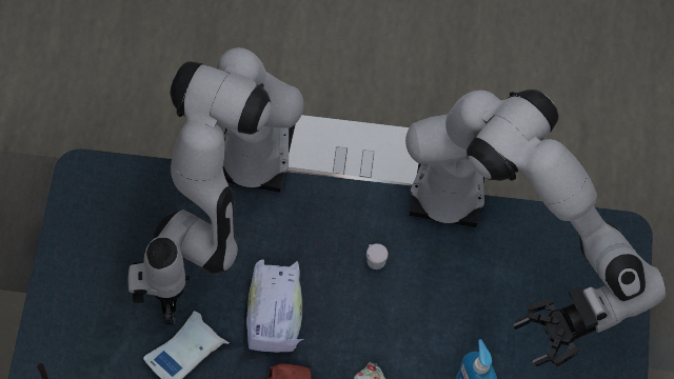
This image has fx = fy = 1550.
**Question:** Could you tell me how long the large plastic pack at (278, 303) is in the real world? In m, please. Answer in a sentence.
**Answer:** In the real world, the longest dimension of the large plastic pack at (278, 303) is about 0.21 meters.

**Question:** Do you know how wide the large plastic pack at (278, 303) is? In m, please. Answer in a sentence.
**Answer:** The width across the large plastic pack at (278, 303) works out to 0.13 meters.

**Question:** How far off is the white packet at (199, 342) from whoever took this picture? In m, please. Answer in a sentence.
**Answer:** The scene depth at the white packet at (199, 342) is 3.70 meters.

